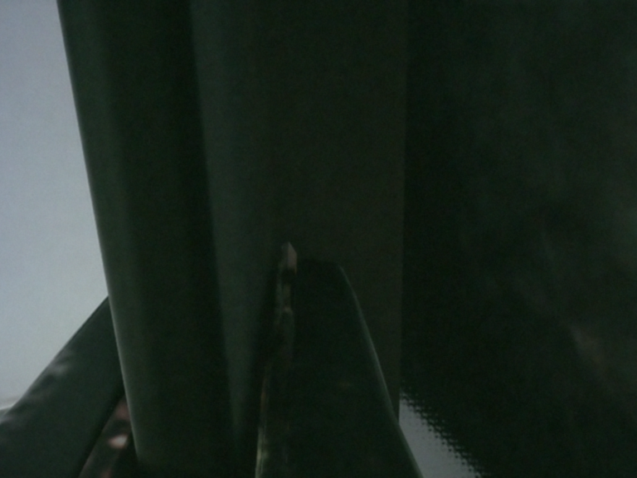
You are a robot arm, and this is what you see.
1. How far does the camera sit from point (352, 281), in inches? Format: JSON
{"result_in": 4}
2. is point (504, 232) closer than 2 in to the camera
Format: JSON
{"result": false}
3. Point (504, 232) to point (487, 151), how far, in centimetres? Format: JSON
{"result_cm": 1}
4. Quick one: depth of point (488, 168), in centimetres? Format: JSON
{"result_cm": 12}
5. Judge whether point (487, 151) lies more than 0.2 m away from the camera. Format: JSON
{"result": false}
